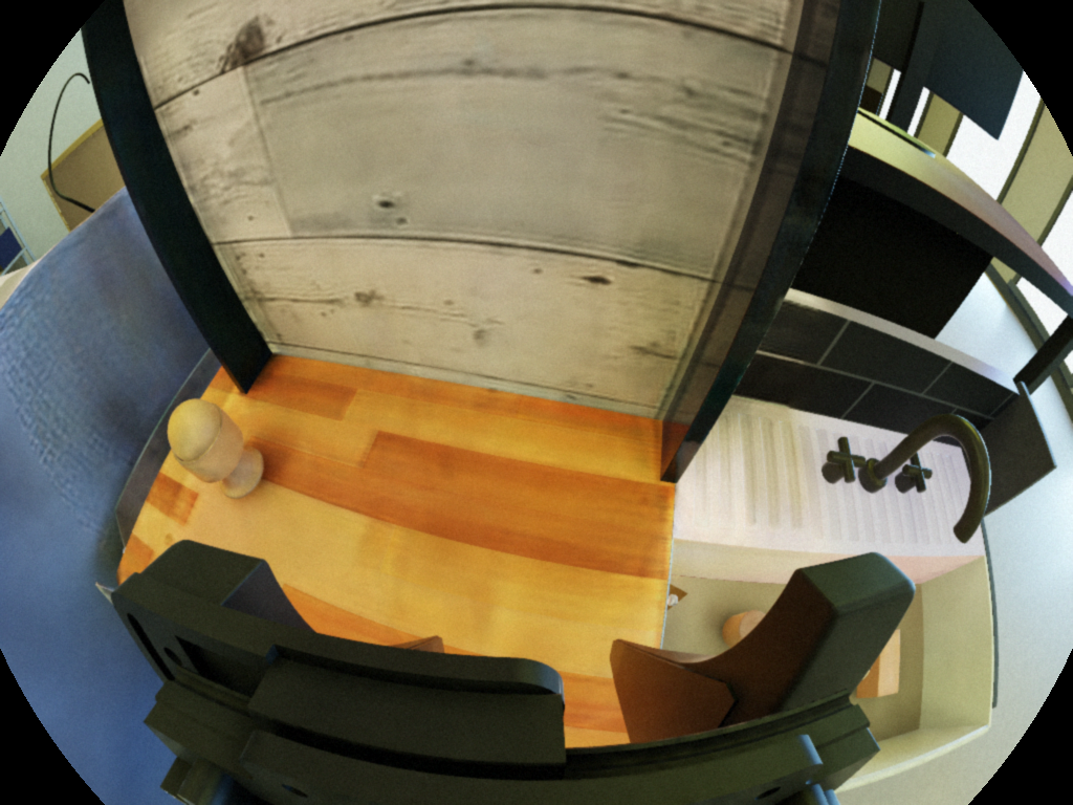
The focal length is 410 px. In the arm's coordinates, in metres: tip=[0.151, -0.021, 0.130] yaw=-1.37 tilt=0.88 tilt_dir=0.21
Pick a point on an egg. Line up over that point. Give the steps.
Egg: pixel (190, 440)
Spot straight below the gripper: (528, 649)
Gap right in the picture ≈ -0.200 m
Gap up in the picture ≈ 0.081 m
Picture right, in the arm's axes = (cos(yaw), sin(yaw)) = (cos(-1.37), sin(-1.37)) = (0.199, -0.980)
Picture up, in the arm's axes = (-sin(yaw), cos(yaw)) = (0.980, 0.199)
Move = gap right · picture right + gap up · picture up = -0.200 · (0.199, -0.980) + 0.081 · (0.980, 0.199) = (0.040, 0.212) m
Goal = tip + move = (0.151, -0.021) + (0.040, 0.212) = (0.191, 0.191) m
Distance to move = √(0.040² + 0.212²) = 0.216 m
Lined up already (within 0.02 m)? 0.216 ≥ 0.02, so no
